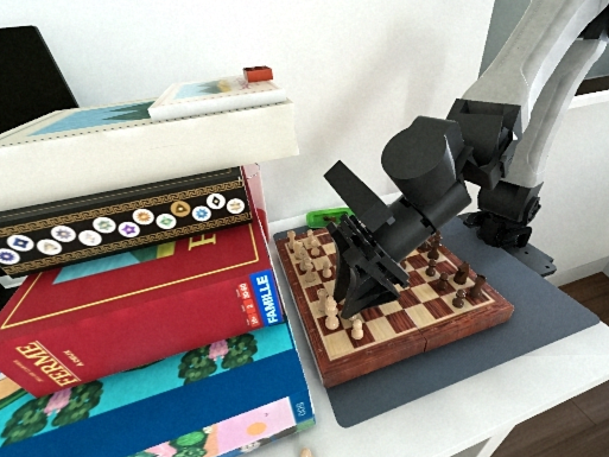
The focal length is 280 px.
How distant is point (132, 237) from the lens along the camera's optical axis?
0.237 meters

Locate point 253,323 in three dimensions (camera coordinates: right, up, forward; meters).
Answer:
(-0.042, -0.079, 0.237)

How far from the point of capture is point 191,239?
25.1 cm

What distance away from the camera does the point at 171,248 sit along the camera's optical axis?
24.3 cm

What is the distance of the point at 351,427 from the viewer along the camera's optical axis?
0.317m

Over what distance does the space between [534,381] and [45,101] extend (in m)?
0.733

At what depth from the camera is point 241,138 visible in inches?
9.19

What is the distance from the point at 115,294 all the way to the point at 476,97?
38.6cm

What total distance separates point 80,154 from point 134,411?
0.189m

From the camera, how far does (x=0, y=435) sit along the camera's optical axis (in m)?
0.199

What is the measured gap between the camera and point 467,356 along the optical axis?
364 mm

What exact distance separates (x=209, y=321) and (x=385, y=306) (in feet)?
0.883

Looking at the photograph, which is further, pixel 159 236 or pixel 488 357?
pixel 488 357

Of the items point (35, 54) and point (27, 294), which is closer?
point (27, 294)

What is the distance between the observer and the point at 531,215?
1.521 ft

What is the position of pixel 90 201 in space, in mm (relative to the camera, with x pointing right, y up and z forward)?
(-164, 22, 219)

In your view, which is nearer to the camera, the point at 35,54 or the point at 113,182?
the point at 113,182
